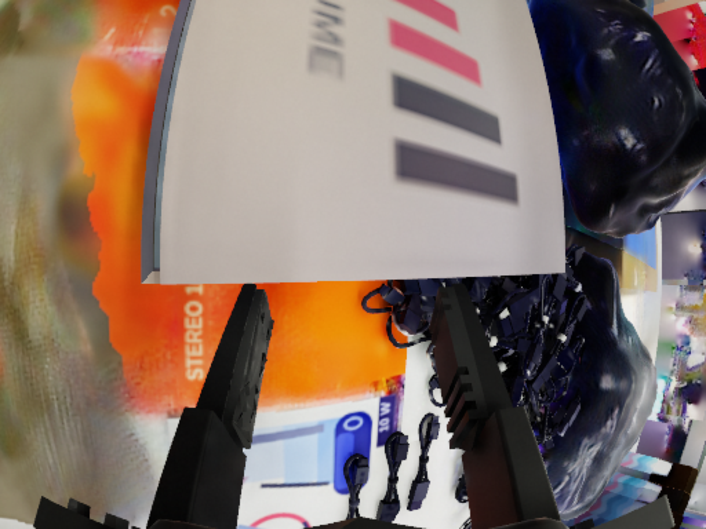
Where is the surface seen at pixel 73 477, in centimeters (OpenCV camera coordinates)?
(-16.0, 12.2, 12.7)

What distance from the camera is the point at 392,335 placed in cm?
22.4

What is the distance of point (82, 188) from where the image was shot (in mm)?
139

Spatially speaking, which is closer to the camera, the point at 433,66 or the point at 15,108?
the point at 433,66

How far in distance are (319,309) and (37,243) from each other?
167 millimetres

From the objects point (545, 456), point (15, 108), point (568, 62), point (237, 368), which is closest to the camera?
point (237, 368)

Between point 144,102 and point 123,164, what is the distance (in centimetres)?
3.8

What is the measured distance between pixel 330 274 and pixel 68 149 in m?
0.184

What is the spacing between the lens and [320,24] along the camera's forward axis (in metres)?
0.043

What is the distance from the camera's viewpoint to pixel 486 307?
0.246 metres

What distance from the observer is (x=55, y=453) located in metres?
0.123

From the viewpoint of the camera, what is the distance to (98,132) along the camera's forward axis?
0.467 feet

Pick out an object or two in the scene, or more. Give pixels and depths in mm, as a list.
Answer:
- heaped black cable (539, 278): 238 mm

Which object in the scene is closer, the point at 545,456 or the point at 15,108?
the point at 15,108

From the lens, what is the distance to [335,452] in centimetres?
21.2

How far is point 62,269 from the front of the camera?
13.5cm

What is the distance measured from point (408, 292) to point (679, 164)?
0.978 feet

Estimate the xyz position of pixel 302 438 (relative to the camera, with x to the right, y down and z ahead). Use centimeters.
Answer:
(-3.2, 11.1, 20.0)
